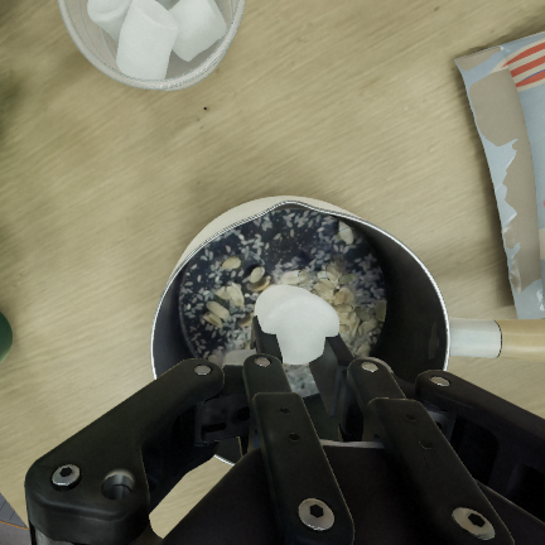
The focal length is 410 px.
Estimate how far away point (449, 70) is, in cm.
25.1
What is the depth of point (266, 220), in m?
0.28
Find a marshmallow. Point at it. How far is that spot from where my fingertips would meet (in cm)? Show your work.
Where the fingertips would meet: pixel (289, 338), depth ≈ 16.8 cm
Marshmallow: pixel (290, 323), depth ≈ 14.5 cm
Forward = object depth − fingertip depth = 14.5 − 16.8 = -2.3 cm
Right of the fingertips ≈ -0.4 cm
Down from the fingertips ≈ -0.9 cm
Distance = √(forward² + right² + down²) = √((-2.3)² + (-0.4)² + (-0.9)²) = 2.5 cm
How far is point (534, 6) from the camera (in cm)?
24.0
